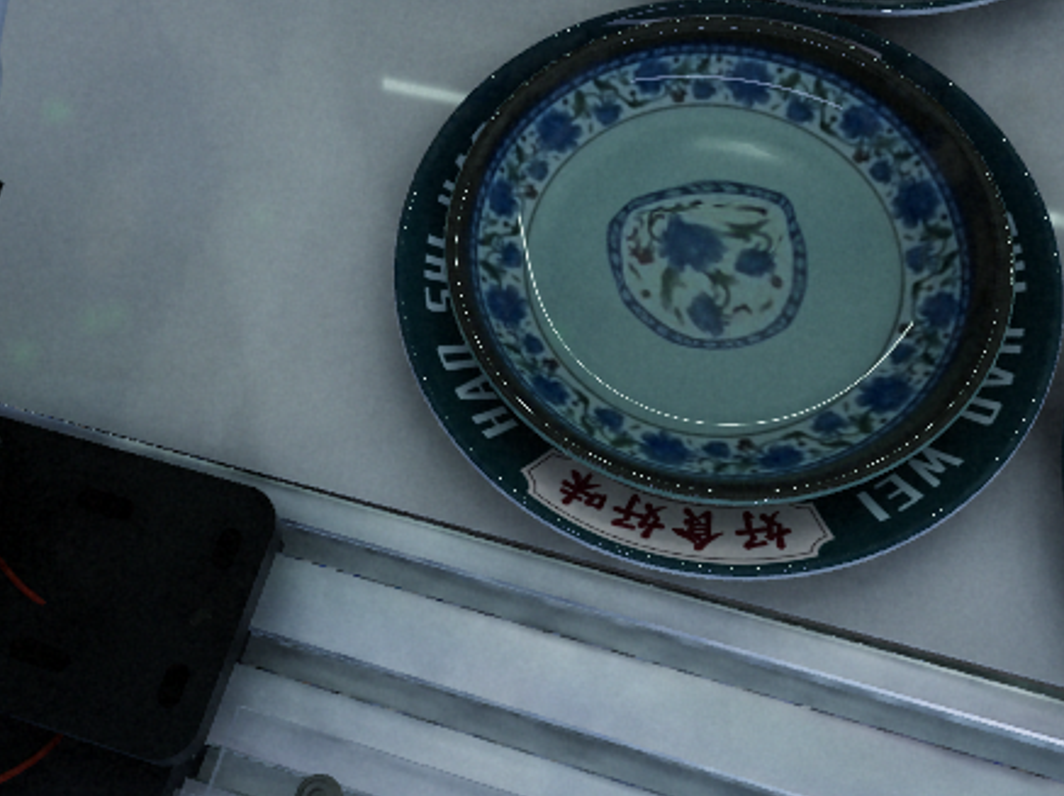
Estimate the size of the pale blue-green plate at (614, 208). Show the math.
Physical size ≈ 15.1 cm
Opposite edges: (445, 261), (1014, 261)
Apparent size = 1014 - 445 = 569 px
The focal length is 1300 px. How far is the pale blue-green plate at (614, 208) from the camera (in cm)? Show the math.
Distance = focal length × physical size / apparent size = 1300 × 15.1 / 569 = 34.5 cm
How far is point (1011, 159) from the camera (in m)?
0.36
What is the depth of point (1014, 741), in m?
0.32
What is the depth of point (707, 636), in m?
0.33
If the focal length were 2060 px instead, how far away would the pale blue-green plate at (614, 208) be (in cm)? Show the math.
Distance = focal length × physical size / apparent size = 2060 × 15.1 / 569 = 54.7 cm
